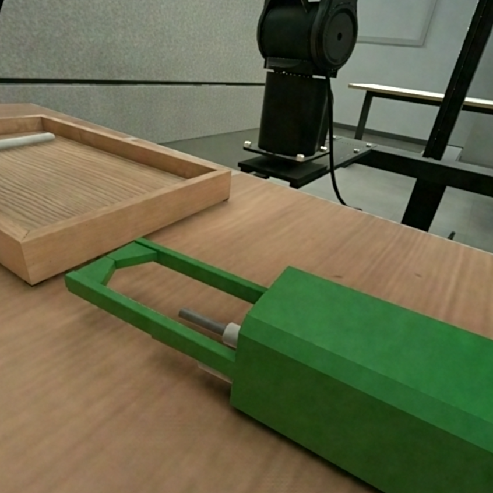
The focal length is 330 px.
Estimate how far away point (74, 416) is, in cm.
10.6
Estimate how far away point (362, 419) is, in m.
0.085
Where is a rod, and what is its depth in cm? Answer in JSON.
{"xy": [42, 138], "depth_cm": 32.5}
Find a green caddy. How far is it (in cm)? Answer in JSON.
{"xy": [351, 387], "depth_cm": 8.3}
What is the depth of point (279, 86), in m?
0.354
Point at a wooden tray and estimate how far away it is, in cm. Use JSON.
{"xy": [23, 190], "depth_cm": 22.7}
